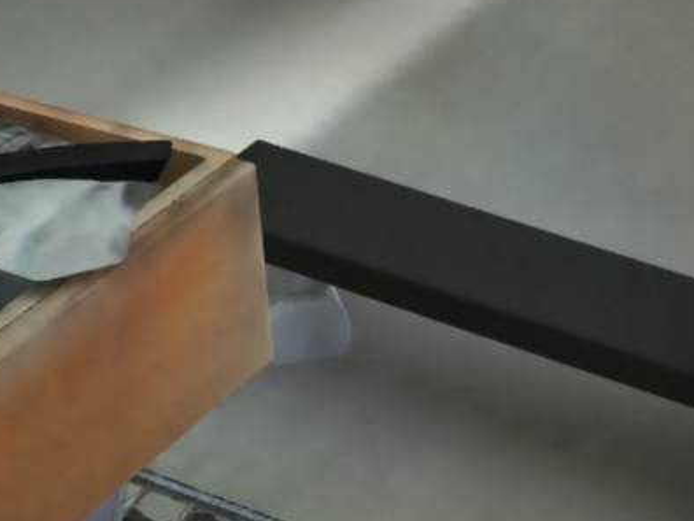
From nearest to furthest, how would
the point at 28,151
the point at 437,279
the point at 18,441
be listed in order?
the point at 18,441 → the point at 28,151 → the point at 437,279

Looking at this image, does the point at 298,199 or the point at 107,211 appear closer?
the point at 107,211

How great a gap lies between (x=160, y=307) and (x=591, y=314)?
533 millimetres

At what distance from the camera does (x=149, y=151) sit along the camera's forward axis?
733 mm

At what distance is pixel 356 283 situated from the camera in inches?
49.46

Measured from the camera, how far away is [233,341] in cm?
74.2

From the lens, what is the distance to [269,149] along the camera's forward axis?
52.55 inches

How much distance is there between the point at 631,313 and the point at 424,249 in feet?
0.326

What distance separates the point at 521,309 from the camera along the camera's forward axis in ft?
4.011

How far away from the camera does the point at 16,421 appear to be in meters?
0.670

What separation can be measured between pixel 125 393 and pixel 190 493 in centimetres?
31.7

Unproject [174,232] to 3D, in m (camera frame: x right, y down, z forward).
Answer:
(-0.043, -0.007, 0.707)

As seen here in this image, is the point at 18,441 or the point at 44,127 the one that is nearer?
the point at 18,441

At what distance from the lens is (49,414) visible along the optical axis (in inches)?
26.79

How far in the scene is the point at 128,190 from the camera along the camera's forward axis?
716 millimetres

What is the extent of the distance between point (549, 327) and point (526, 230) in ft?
0.260

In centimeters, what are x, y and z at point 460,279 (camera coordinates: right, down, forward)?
(4.9, 0.8, 124.2)

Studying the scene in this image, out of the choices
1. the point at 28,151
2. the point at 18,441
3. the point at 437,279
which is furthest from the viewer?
the point at 437,279

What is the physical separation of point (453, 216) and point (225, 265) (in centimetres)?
56.3

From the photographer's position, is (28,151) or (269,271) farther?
(269,271)

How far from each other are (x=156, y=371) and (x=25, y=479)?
0.053 m

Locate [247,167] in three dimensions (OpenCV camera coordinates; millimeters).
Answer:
(-25, -24, 730)

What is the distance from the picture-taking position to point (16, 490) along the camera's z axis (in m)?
0.676
